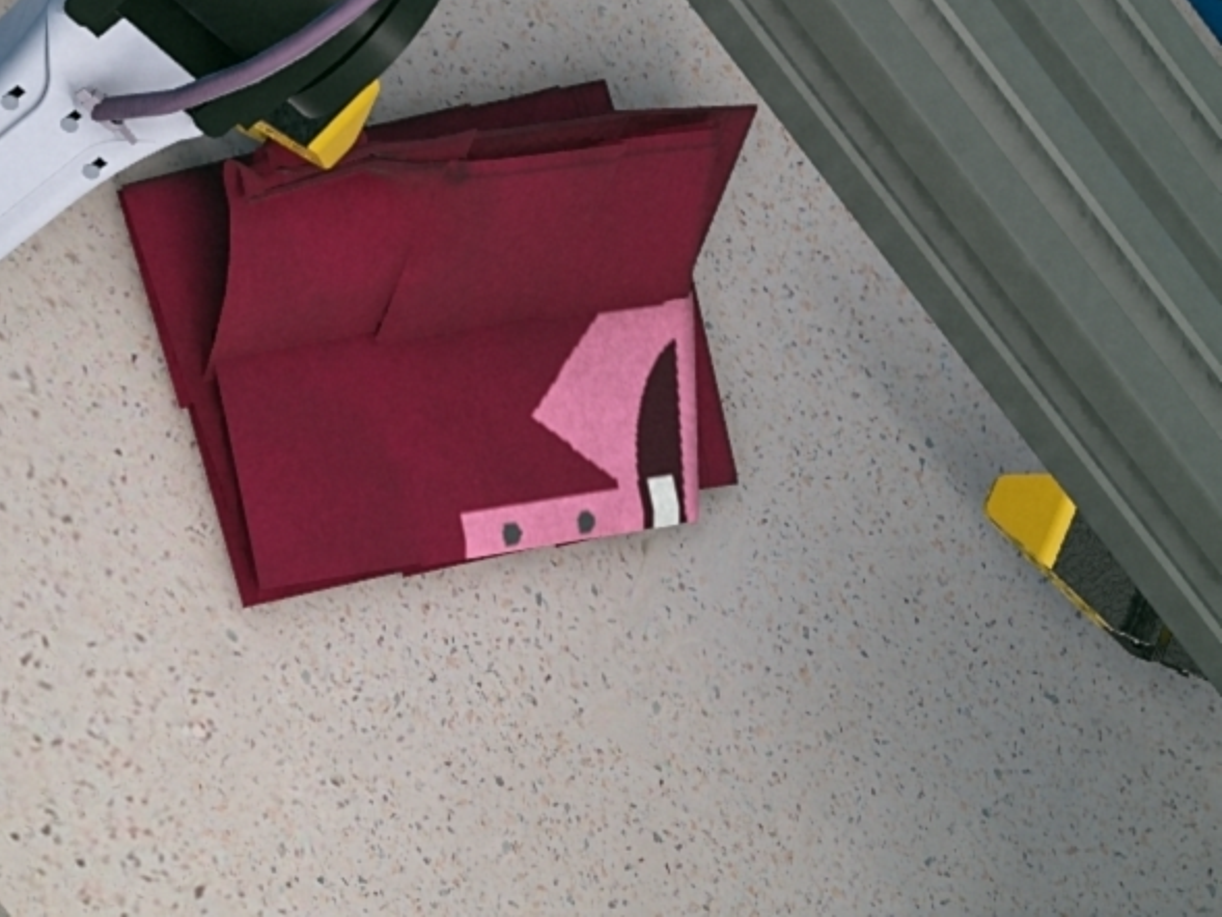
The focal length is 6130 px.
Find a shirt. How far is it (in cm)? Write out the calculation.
Pixel: (359, 380)
Opposite edges: (429, 112), (513, 553)
Size in the image = sqrt((513 - 429)^2 + (553 - 112)^2) = 449 px
Actual size: about 16.6 cm
Depth = focal length * actual size / size in the image = 6130 * 16.6 / 449 = 226.6 cm
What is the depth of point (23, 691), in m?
2.093
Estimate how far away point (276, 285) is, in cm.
214.3
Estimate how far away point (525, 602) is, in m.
2.230
